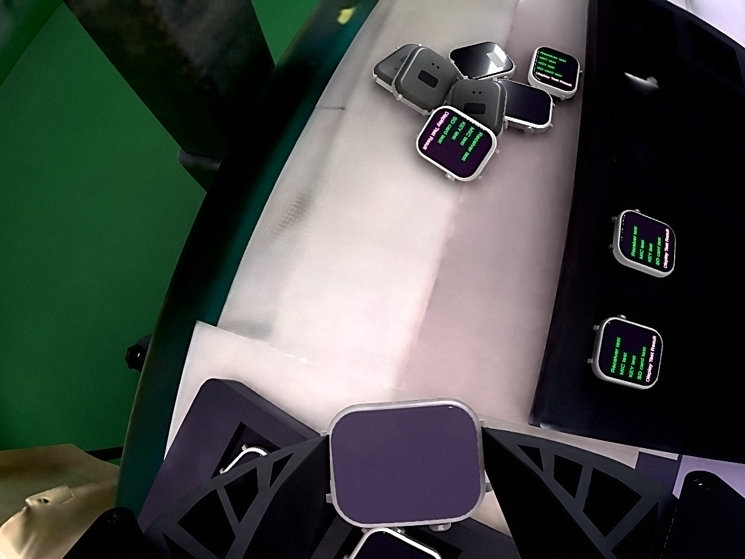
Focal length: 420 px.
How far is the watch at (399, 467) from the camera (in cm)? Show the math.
Physical span ≈ 4.3 cm
Opposite edges: (330, 472), (484, 461)
Span in the image = √((484 - 330)² + (472 - 461)²) = 154 px
Distance = focal length · physical span / span in the image = 420 · 4.3 / 154 = 11.7 cm
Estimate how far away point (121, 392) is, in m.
0.966
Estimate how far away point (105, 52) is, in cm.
22.3
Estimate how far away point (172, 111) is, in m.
0.309
